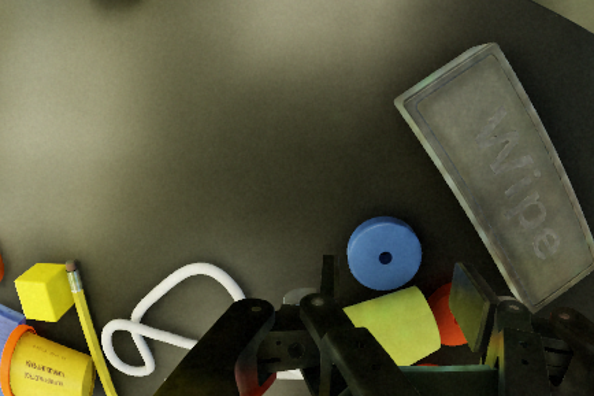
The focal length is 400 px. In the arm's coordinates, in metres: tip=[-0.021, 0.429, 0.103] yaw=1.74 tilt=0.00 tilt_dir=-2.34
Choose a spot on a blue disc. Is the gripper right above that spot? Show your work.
Blue disc: at (379, 267)
Where the gripper would land: (384, 246)
Offset right in the picture ≈ -0.003 m
Offset up in the picture ≈ -0.007 m
Picture right, in the arm's axes = (cos(yaw), sin(yaw)) = (cos(1.74), sin(1.74)) = (-0.168, 0.986)
Picture up, in the arm's axes = (-sin(yaw), cos(yaw)) = (-0.986, -0.168)
Move = offset right × picture right + offset up × picture up = -0.003 × (-0.168, 0.986) + (-0.007) × (-0.986, -0.168) = (0.007, -0.002) m
Goal = tip + move = (-0.021, 0.429) + (0.007, -0.002) = (-0.014, 0.427) m
Distance to move = √(0.007² + (-0.002)²) = 0.007 m
Lined up (within 0.02 m)? 0.007 < 0.02, so yes
